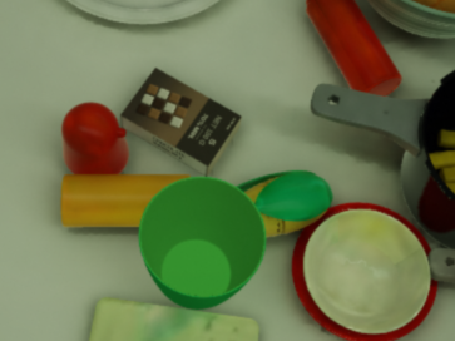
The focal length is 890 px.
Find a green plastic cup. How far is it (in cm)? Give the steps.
Pixel: (219, 222)
Edges: (155, 194), (245, 284)
Apparent span = sqrt((245 - 155)^2 + (284 - 194)^2) = 127 px
Actual span ≈ 8.2 cm
Depth = focal length * actual span / apparent span = 890 * 8.2 / 127 = 57.5 cm
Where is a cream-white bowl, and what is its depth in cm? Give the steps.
Pixel: (351, 285)
Edges: (303, 271), (429, 271)
Apparent span = 429 - 303 = 126 px
Actual span ≈ 8.1 cm
Depth = focal length * actual span / apparent span = 890 * 8.1 / 126 = 57.2 cm
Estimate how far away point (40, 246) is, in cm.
61.5
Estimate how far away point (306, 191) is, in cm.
59.4
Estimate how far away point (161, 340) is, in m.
0.580
